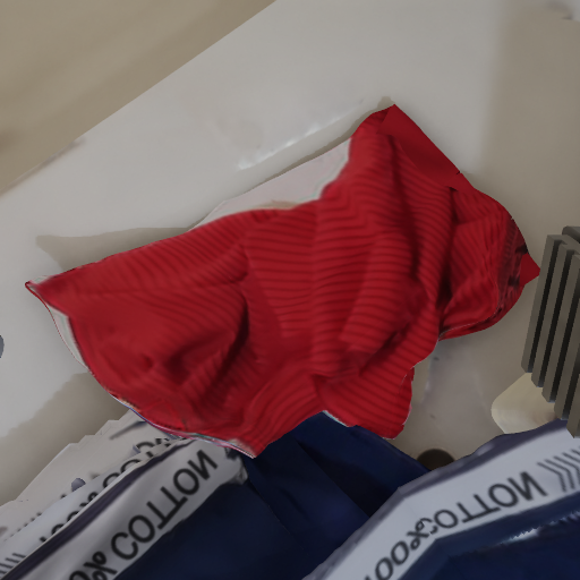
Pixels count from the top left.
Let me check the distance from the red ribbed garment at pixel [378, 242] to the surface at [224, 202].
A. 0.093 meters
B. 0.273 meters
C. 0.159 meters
A
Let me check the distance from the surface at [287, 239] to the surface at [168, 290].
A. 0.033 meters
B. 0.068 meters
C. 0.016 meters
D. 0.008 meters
B
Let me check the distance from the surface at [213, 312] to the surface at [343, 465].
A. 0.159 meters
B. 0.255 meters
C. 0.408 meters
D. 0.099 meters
D
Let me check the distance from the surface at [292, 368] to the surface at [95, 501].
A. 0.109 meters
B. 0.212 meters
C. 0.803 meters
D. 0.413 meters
A
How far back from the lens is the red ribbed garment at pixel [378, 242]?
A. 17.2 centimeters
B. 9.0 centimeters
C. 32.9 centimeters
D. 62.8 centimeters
C
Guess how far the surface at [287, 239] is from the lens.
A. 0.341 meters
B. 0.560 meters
A
